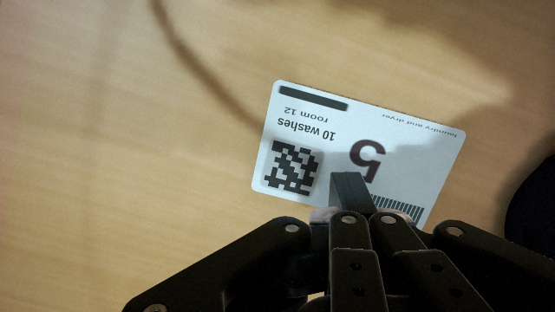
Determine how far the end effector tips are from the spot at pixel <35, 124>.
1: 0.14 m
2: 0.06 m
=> 1
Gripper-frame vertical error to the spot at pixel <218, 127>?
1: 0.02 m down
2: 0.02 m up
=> 2
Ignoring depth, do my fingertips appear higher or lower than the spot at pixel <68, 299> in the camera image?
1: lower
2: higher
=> 2
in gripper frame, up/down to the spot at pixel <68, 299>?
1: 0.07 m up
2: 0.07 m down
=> 2
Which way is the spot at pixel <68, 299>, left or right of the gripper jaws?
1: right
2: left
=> 2
